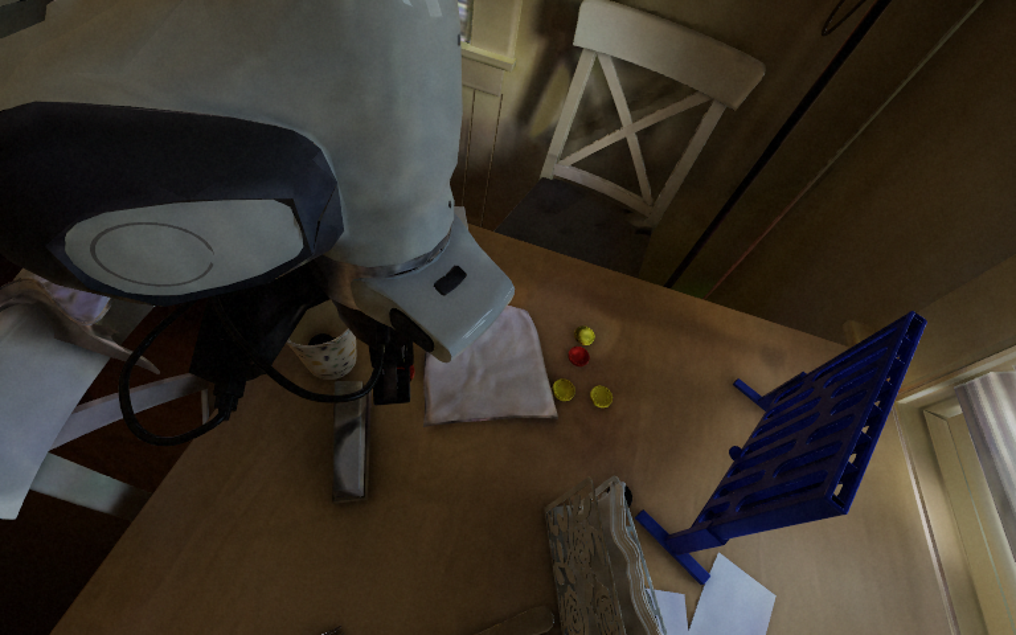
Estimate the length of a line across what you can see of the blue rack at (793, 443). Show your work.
True span ≈ 33.6 cm
Edges: (694, 579), (874, 333)
Apparent span = √((874 − 694)² + (579 − 333)²) = 305 px
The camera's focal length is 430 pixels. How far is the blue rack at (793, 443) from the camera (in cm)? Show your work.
Depth = focal length × true span ÷ apparent span = 430 × 33.6 ÷ 305 = 47.4 cm
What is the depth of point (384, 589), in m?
0.436
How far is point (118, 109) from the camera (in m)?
0.122
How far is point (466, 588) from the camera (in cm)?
44.8
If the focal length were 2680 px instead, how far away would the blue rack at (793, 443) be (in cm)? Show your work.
Depth = focal length × true span ÷ apparent span = 2680 × 33.6 ÷ 305 = 295.2 cm
